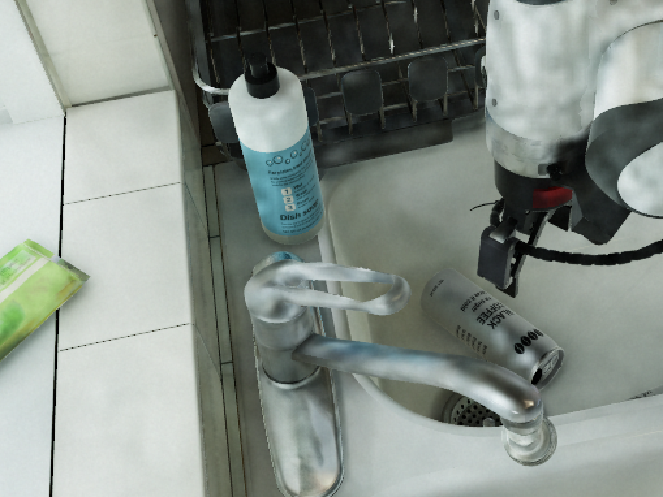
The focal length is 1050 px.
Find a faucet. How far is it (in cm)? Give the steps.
Pixel: (296, 452)
Opposite edges: (261, 410), (337, 399)
Apparent span = √((337 - 261)² + (410 - 399)²) = 77 px
Physical span ≈ 6.2 cm
Distance = focal length · physical span / apparent span = 1050 · 6.2 / 77 = 84.5 cm
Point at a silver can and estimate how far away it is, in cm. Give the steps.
Pixel: (472, 323)
Opposite edges: (425, 282), (554, 375)
Apparent span = √((554 - 425)² + (375 - 282)²) = 159 px
Physical span ≈ 16.2 cm
Distance = focal length · physical span / apparent span = 1050 · 16.2 / 159 = 107.0 cm
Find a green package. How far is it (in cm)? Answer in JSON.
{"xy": [7, 306], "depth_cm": 83.0}
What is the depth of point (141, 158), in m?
0.958
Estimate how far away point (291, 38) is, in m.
1.155
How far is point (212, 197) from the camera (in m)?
1.035
